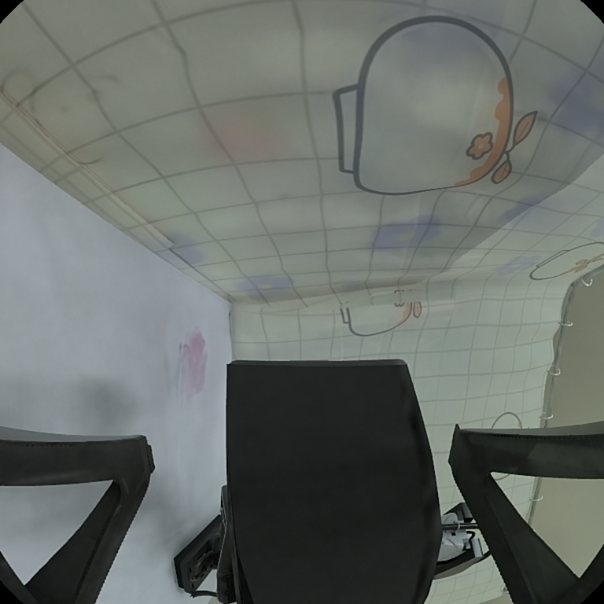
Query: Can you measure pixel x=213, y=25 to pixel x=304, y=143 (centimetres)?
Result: About 11cm.
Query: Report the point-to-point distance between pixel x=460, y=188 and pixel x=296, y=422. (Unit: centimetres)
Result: About 30cm.
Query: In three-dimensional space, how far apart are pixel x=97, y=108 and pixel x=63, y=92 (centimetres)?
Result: About 3cm.
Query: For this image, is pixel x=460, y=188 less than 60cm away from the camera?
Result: Yep.
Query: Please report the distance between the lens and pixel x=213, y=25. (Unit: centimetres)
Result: About 10cm.
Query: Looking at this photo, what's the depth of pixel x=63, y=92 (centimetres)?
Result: About 10cm.
